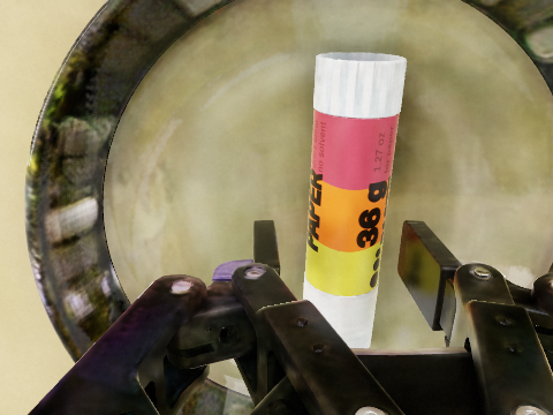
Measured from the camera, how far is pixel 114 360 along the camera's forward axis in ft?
0.291

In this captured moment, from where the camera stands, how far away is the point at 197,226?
19.4cm

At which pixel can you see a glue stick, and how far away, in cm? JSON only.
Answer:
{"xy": [347, 182], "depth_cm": 15.6}

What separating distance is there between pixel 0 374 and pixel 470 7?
10.17 inches

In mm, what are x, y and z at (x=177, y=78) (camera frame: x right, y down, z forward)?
(-33, -43, 158)

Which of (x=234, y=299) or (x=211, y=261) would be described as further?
(x=211, y=261)

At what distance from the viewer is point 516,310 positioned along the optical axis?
3.95 inches

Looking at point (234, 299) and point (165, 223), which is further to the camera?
point (165, 223)

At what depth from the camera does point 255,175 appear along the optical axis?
0.634 ft

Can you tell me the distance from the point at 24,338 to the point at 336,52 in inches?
7.62

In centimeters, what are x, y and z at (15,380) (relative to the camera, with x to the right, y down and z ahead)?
(-13.0, 8.7, 23.4)

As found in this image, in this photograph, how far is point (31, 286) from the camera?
0.215 meters

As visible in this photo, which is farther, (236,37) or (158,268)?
(158,268)

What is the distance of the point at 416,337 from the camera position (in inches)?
8.07

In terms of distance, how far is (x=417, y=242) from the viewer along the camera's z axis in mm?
152

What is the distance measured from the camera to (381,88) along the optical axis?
0.144 m

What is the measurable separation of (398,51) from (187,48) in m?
0.073

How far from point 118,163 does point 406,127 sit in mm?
110
